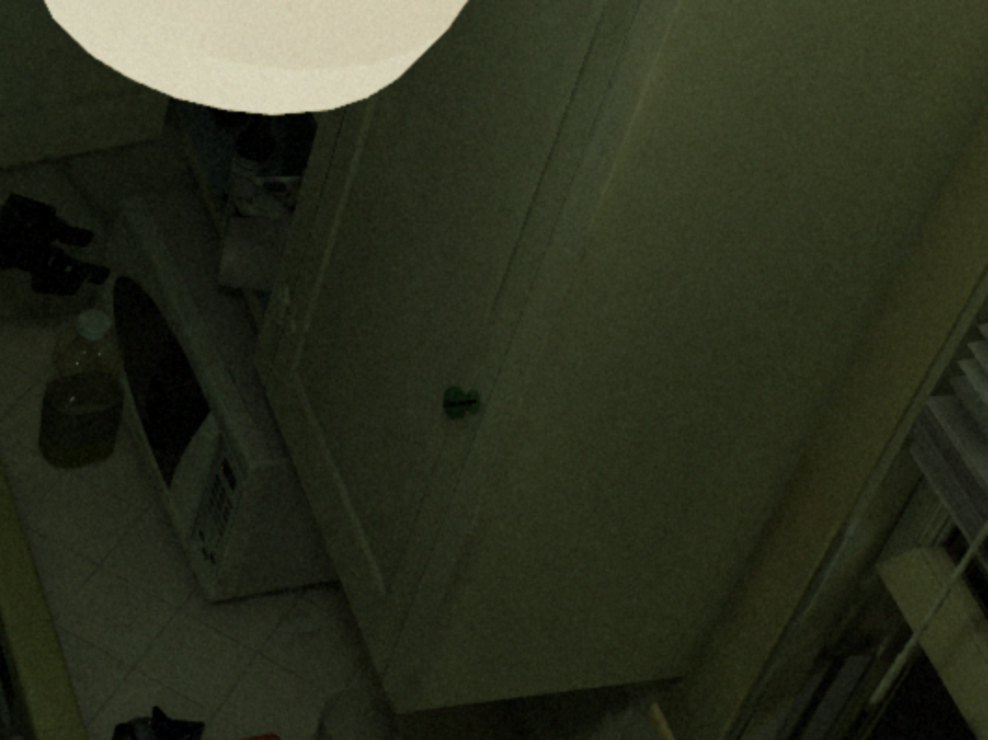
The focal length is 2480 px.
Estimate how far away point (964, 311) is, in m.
2.089
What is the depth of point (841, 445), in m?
2.262
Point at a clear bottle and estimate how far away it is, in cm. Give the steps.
Pixel: (77, 443)
Edges: (44, 392), (122, 402)
Span in pixels = sqrt((122 - 44)^2 + (402 - 392)^2) = 79 px
Real span: about 9.5 cm
Depth = focal length * real span / span in pixels = 2480 * 9.5 / 79 = 298.2 cm
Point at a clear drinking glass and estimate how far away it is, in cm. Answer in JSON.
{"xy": [352, 737], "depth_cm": 277.1}
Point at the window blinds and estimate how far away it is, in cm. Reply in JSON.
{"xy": [947, 432], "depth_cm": 210.1}
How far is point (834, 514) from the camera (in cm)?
228.1
